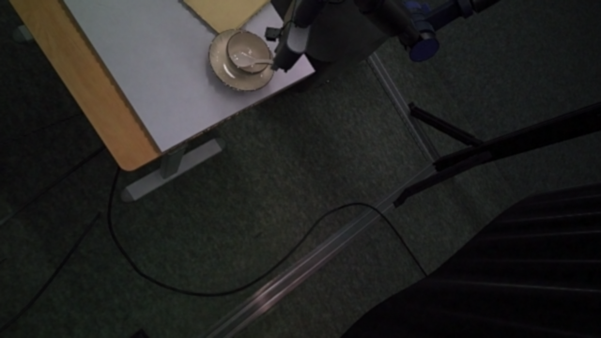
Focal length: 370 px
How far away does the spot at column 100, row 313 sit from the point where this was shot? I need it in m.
1.30
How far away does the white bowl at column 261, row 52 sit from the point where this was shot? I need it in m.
1.01
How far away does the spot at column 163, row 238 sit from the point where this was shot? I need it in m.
1.42
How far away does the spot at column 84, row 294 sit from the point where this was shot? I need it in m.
1.29
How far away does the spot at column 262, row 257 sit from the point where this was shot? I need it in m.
1.55
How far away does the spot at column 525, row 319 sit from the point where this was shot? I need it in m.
1.13
